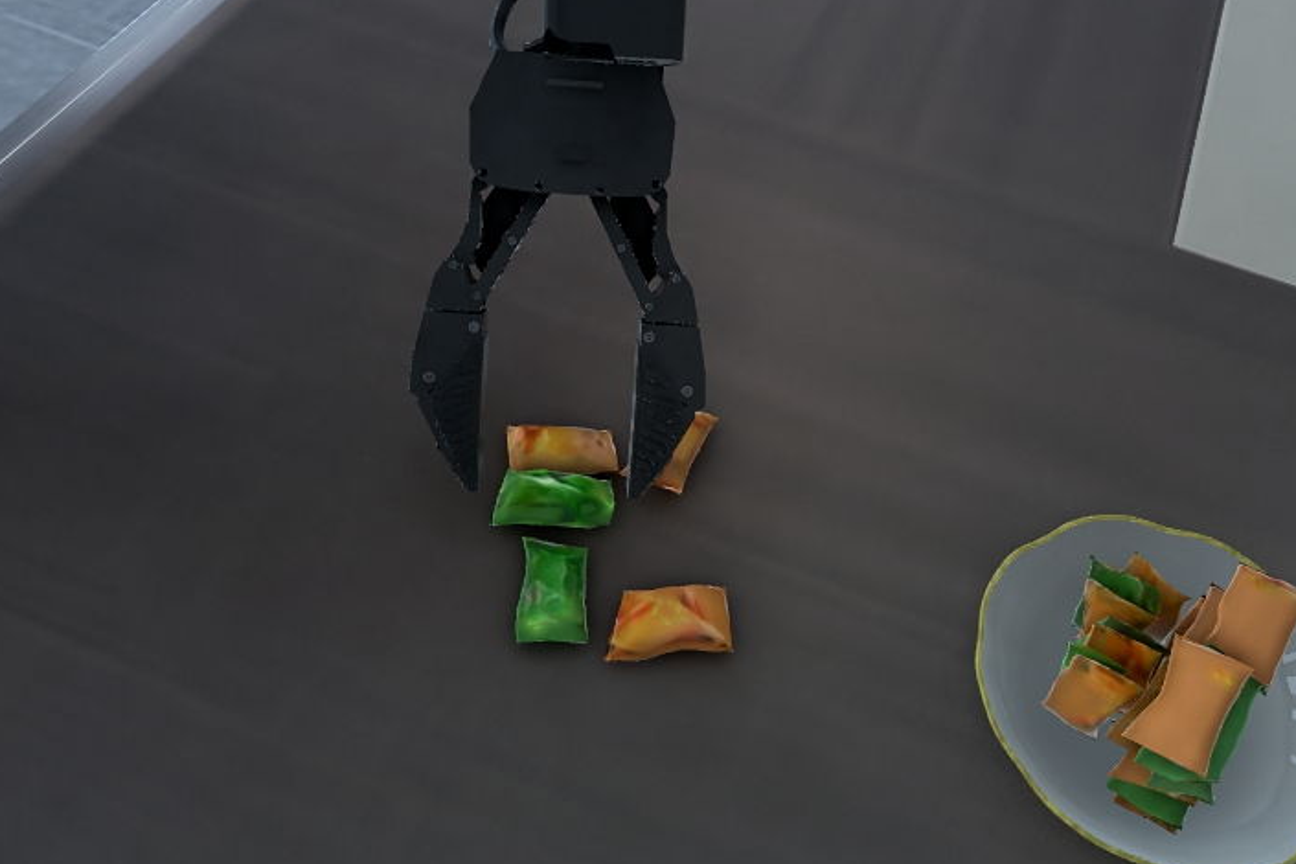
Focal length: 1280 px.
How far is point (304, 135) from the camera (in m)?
0.716
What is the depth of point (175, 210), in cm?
67.0
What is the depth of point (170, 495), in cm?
56.2
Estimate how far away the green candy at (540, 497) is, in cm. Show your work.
Real span: about 5.1 cm
Endpoints: (498, 497), (613, 499)
Span in pixels = sqrt((613 - 498)^2 + (499 - 497)^2) = 115 px
Distance from the camera = focal length * real span / span in pixels = 1280 * 5.1 / 115 = 56.8 cm
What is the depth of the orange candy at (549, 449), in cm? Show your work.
Real span: about 5.0 cm
Endpoints: (507, 448), (615, 451)
Span in pixels = sqrt((615 - 507)^2 + (451 - 448)^2) = 108 px
Distance from the camera = focal length * real span / span in pixels = 1280 * 5.0 / 108 = 59.3 cm
